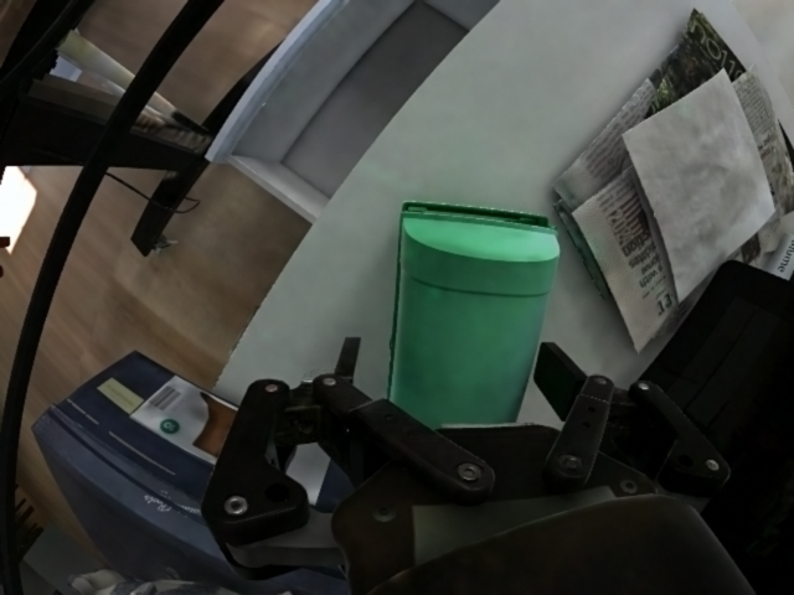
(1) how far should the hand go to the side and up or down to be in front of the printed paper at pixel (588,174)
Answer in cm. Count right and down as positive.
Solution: (+10.2, -9.5)
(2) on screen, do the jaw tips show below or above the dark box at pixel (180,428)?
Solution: above
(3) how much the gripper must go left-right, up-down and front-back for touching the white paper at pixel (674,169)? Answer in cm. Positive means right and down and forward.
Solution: (+16.5, -10.8, +3.3)
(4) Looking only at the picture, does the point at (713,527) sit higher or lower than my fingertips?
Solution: lower
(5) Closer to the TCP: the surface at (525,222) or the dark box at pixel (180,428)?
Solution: surface at (525,222)
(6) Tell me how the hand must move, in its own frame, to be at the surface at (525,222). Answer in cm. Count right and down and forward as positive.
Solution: (+4.8, -6.1, +3.3)
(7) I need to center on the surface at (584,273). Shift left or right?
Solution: right
